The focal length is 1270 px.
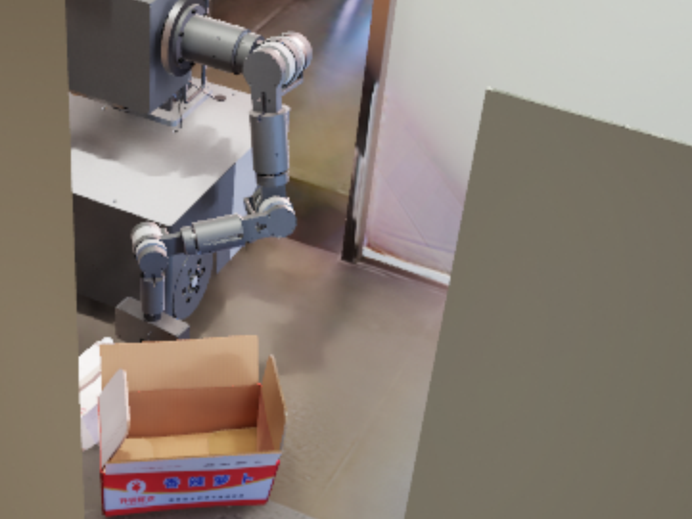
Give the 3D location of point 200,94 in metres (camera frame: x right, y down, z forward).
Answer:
(-0.342, -0.386, 2.970)

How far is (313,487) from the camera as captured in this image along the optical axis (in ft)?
8.07

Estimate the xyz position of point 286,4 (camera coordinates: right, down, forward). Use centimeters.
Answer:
(-19.5, -83.4, 417.2)

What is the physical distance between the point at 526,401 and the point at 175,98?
5.103 feet

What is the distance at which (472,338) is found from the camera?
149.8 centimetres

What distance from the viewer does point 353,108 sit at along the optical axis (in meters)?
3.67

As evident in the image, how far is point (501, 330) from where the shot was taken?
4.840 ft

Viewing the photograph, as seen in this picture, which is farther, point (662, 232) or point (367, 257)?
point (367, 257)

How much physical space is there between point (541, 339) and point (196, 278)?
1429 mm

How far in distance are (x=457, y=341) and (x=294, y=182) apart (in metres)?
1.86

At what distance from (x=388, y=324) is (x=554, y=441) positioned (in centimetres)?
136.8

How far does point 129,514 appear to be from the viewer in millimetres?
2353

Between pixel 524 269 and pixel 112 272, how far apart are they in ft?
4.78

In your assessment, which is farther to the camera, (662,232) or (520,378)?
(520,378)

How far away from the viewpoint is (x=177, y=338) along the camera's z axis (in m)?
2.50

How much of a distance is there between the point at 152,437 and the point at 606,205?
4.616 ft

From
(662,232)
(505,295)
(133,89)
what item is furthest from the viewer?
(133,89)

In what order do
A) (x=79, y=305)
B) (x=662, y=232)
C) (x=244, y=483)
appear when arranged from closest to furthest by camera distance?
(x=662, y=232)
(x=244, y=483)
(x=79, y=305)

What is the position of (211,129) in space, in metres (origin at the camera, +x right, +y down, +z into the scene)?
(-0.305, -0.296, 2.880)

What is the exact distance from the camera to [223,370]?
2.48 meters

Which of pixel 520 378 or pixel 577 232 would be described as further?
pixel 520 378

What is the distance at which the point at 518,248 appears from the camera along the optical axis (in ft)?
4.61

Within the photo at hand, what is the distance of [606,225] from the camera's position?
134.8cm
